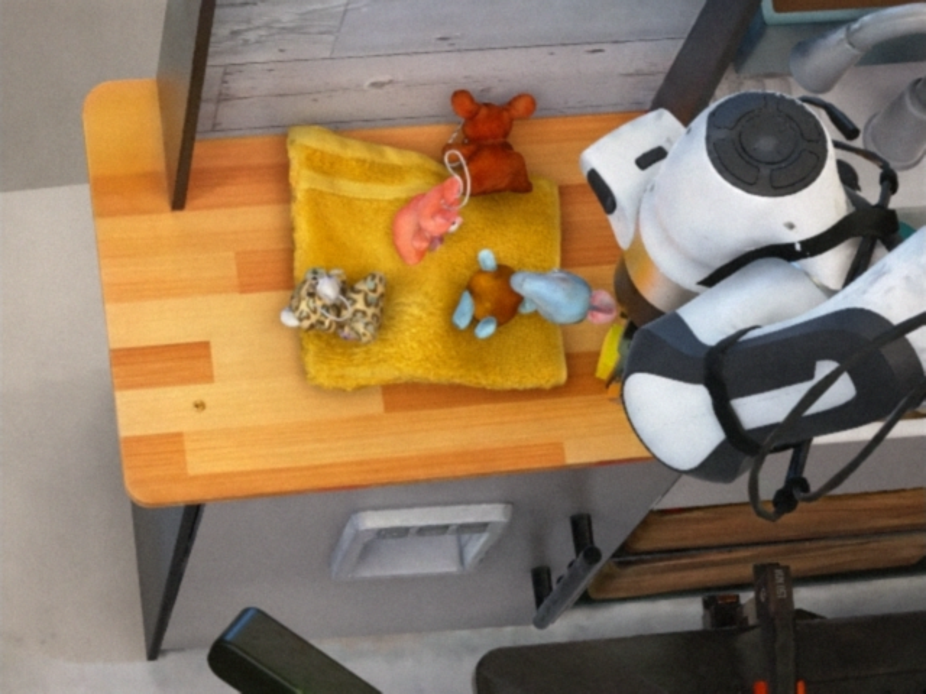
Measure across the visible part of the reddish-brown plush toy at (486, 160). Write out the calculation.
Physical span ≈ 6.3 cm
Edge pixels: (485, 194), (490, 102)
Span in the image = √((490 - 485)² + (194 - 102)²) = 92 px
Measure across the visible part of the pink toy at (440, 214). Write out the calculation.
Physical span ≈ 3.7 cm
Edge pixels: (416, 194), (457, 228)
Span in the image = √((457 - 416)² + (228 - 194)²) = 53 px
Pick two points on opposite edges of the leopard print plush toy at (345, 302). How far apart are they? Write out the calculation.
Physical span ≈ 6.1 cm
Edge pixels: (293, 291), (383, 310)
Span in the image = √((383 - 293)² + (310 - 291)²) = 92 px
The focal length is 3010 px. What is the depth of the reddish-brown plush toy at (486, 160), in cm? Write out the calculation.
Depth = focal length × physical span / span in the image = 3010 × 6.3 / 92 = 206.1 cm
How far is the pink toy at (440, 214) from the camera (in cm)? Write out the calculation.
Depth = focal length × physical span / span in the image = 3010 × 3.7 / 53 = 210.1 cm
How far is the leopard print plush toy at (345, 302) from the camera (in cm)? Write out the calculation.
Depth = focal length × physical span / span in the image = 3010 × 6.1 / 92 = 199.6 cm
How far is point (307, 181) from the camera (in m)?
2.004
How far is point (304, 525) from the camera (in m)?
2.111
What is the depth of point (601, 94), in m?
2.053
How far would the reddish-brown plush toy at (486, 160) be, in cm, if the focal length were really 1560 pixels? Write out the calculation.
Depth = focal length × physical span / span in the image = 1560 × 6.3 / 92 = 106.8 cm
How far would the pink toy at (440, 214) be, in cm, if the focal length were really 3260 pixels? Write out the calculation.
Depth = focal length × physical span / span in the image = 3260 × 3.7 / 53 = 227.6 cm
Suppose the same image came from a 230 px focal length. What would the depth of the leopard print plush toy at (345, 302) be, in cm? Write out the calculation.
Depth = focal length × physical span / span in the image = 230 × 6.1 / 92 = 15.2 cm
